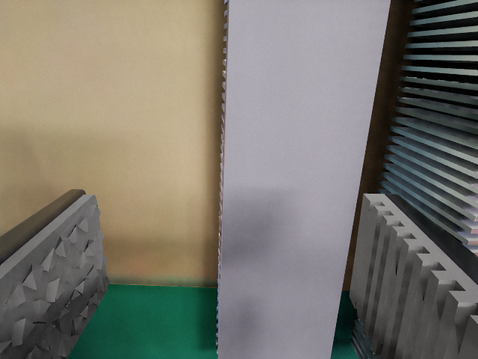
- Gripper pointing at point x=150, y=87 with under 0.02 m of offset from its axis?
- no
- Self-check: in my camera frame, up or down to aim at point x=450, y=90?
- up
- What is the forward (approach-axis) distance from the jaw tips to point x=150, y=87?
- roughly 0.047 m
- left or right for point x=165, y=159
- left
- Q: lateral offset of point x=450, y=90 from the end effector's fingertips.
- 0.065 m to the right
- on the wrist cam picture how far up or down is point x=165, y=159 from where the fingers aim
- 0.005 m up
